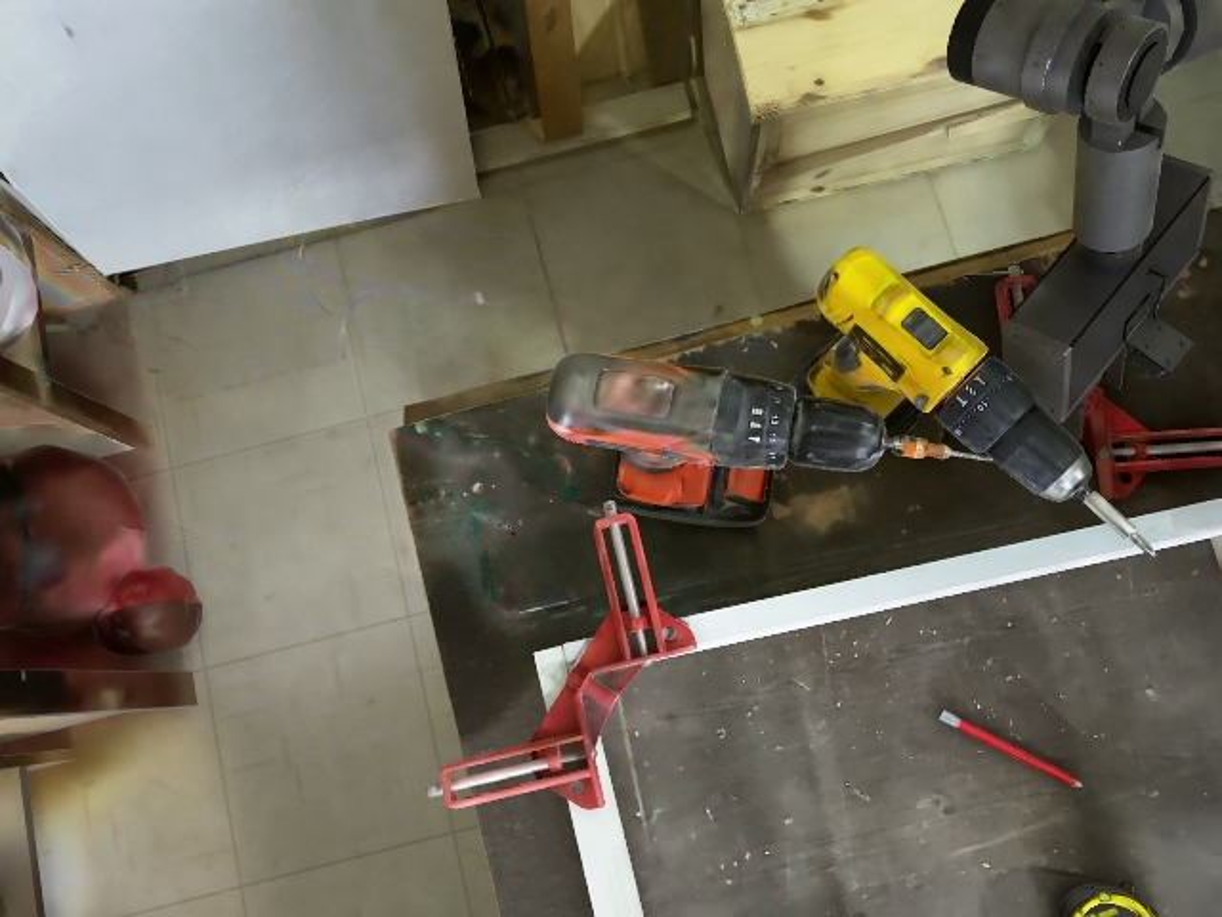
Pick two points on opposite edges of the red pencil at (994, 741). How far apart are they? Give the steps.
Physical size ≈ 10.9 cm
Edges: (939, 713), (1082, 786)
Apparent size = √((1082 − 939)² + (786 − 713)²) = 161 px
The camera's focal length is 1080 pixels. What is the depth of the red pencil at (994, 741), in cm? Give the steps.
Distance = focal length × physical size ÷ apparent size = 1080 × 10.9 ÷ 161 = 73.1 cm
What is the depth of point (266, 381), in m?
1.814
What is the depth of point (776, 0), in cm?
152.6
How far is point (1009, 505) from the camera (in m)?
0.813
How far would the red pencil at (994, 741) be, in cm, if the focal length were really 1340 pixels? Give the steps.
Distance = focal length × physical size ÷ apparent size = 1340 × 10.9 ÷ 161 = 90.7 cm
